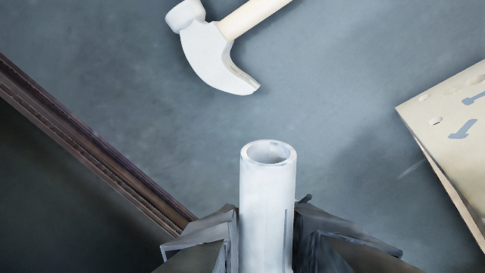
Input: Does the toy hammer lie left or right of the jaws?
Output: left
Input: How far away along the pointing direction is the toy hammer from the gripper fingertips? (Unit: millimetres)
Output: 117 mm
Input: Tell me whether the hand should shift up or down, as the wrist camera sees it, to point at the toy hammer.
Output: up
